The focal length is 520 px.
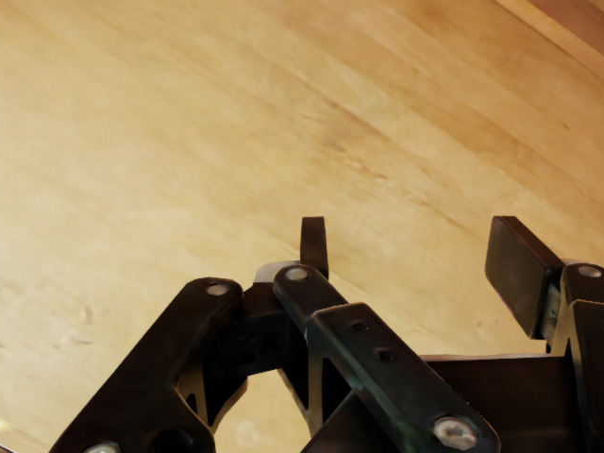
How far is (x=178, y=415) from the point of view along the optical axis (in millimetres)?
78

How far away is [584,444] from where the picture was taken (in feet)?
0.247

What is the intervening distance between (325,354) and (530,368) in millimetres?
37

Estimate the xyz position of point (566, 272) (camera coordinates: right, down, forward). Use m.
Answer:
(0.061, 0.011, 0.120)

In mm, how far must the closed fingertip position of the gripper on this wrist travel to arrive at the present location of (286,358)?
67

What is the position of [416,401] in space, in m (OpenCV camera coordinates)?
(0.017, 0.025, 0.074)

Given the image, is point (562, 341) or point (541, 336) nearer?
point (562, 341)

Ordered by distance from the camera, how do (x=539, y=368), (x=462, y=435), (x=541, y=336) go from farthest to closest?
(x=541, y=336) > (x=539, y=368) > (x=462, y=435)

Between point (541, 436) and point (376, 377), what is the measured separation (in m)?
0.026

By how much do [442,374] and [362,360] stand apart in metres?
0.017

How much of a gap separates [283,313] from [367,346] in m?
0.032

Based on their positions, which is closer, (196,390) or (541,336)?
(196,390)

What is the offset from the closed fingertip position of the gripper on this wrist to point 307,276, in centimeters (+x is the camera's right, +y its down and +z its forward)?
(-3.1, 0.7, -5.0)

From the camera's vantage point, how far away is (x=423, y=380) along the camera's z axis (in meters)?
0.079

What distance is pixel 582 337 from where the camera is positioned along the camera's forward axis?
0.090m

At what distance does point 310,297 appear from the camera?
109 millimetres

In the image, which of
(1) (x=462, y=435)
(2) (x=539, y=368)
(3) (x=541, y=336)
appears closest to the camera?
(1) (x=462, y=435)

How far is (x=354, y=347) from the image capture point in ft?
0.284

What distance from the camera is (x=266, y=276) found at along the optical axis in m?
0.130

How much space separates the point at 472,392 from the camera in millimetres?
86

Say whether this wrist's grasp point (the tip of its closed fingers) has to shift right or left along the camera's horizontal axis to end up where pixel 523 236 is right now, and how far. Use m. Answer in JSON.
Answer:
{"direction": "right", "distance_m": 0.030}

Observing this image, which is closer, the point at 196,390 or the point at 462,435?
the point at 462,435

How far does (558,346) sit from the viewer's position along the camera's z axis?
11.0 centimetres

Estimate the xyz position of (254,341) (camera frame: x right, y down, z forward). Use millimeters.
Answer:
(-11, 25, 115)
